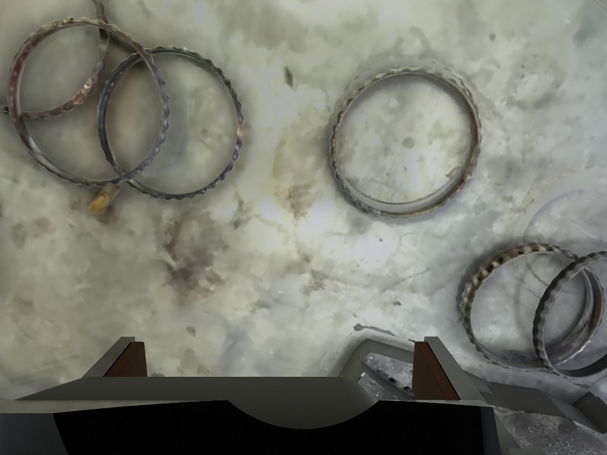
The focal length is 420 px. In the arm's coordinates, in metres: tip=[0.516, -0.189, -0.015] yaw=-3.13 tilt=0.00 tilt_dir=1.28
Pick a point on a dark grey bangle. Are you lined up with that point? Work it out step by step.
Dark grey bangle: pixel (548, 296)
Going straight down, the gripper lands at: (289, 267)
Error right in the picture ≈ 0.112 m
Error up in the picture ≈ -0.007 m
Picture right, in the arm's axes = (cos(yaw), sin(yaw)) = (cos(-3.13), sin(-3.13)) = (-1.000, -0.012)
Picture up, in the arm's axes = (-sin(yaw), cos(yaw)) = (0.012, -1.000)
Move = error right × picture right + error up × picture up = 0.112 × (-1.000, -0.012) + (-0.007) × (0.012, -1.000) = (-0.112, 0.006) m
Goal = tip + move = (0.516, -0.189) + (-0.112, 0.006) = (0.404, -0.183) m
Length of the move = √((-0.112)² + 0.006²) = 0.112 m
Lined up (within 0.02 m)? 0.112 ≥ 0.02, so no
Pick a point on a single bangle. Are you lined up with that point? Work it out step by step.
Single bangle: pixel (475, 150)
Going straight down, the gripper lands at: (289, 267)
Error right in the picture ≈ 0.080 m
Error up in the picture ≈ 0.054 m
Picture right, in the arm's axes = (cos(yaw), sin(yaw)) = (cos(-3.13), sin(-3.13)) = (-1.000, -0.012)
Picture up, in the arm's axes = (-sin(yaw), cos(yaw)) = (0.012, -1.000)
Move = error right × picture right + error up × picture up = 0.080 × (-1.000, -0.012) + 0.054 × (0.012, -1.000) = (-0.079, -0.055) m
Goal = tip + move = (0.516, -0.189) + (-0.079, -0.055) = (0.437, -0.244) m
Length of the move = √((-0.079)² + (-0.055)²) = 0.096 m
Lined up (within 0.02 m)? 0.096 ≥ 0.02, so no
